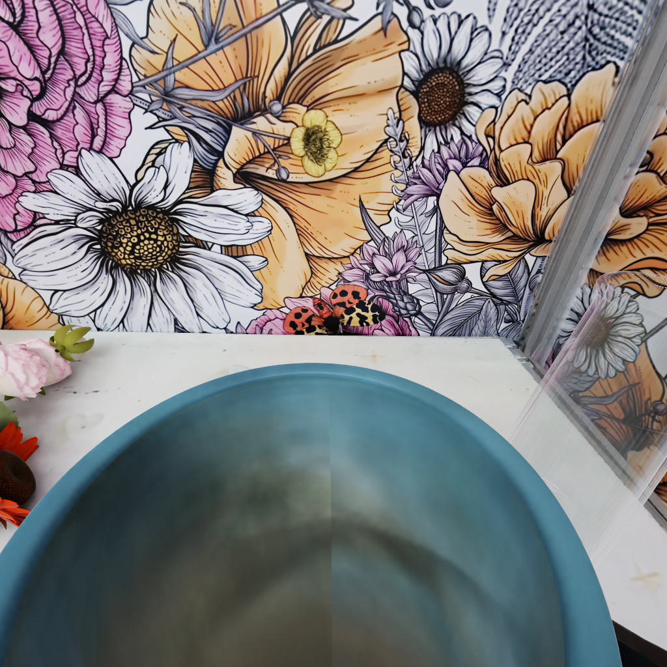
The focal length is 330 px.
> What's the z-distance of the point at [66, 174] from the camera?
About 0.386m.
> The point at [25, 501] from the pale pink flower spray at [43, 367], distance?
It's about 0.124m.
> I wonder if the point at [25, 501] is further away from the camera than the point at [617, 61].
no
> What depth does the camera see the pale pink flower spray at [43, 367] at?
About 0.321m.
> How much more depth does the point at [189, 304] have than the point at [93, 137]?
That's about 0.112m.
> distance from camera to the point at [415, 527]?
It's 0.083m away.
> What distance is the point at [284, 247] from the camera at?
The camera is 0.442m from the point at [284, 247].
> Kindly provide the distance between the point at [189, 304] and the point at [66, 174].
Looks like 0.200m.
